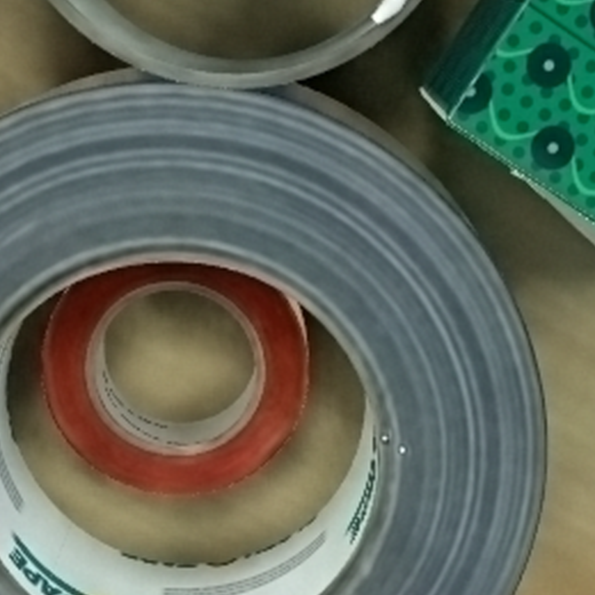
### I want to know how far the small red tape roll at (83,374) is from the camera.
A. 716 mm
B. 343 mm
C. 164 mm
B

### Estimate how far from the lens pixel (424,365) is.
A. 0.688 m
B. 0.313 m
B

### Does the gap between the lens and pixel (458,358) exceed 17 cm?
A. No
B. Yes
B

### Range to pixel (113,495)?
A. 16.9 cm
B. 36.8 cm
B

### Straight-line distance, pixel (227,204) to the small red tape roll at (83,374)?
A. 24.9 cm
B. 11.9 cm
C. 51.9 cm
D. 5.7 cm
D

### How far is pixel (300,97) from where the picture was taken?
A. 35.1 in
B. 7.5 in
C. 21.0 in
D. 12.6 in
D

